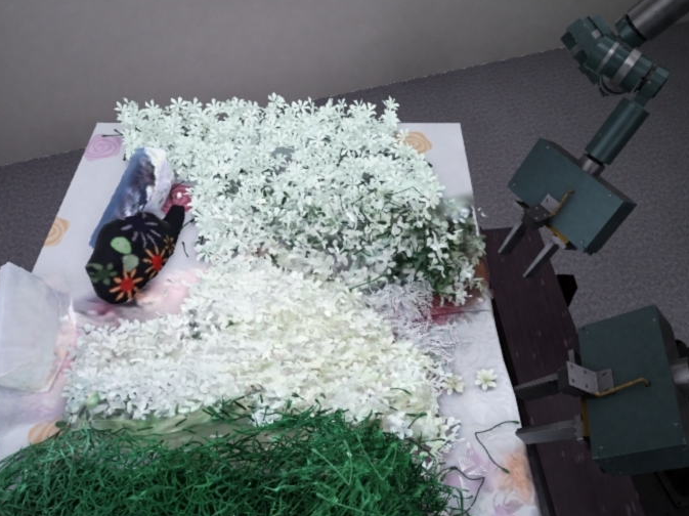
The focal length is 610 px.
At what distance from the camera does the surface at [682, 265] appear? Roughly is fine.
It's roughly 212 centimeters from the lens.
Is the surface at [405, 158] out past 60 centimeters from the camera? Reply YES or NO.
YES.
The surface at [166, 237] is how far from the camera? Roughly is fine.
It's about 105 centimeters away.
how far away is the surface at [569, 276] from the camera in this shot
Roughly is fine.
About 144 centimeters.
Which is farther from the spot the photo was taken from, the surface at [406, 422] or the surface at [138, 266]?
The surface at [138, 266], I'd say.
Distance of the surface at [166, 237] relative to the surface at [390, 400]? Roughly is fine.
About 49 centimeters, straight-line.
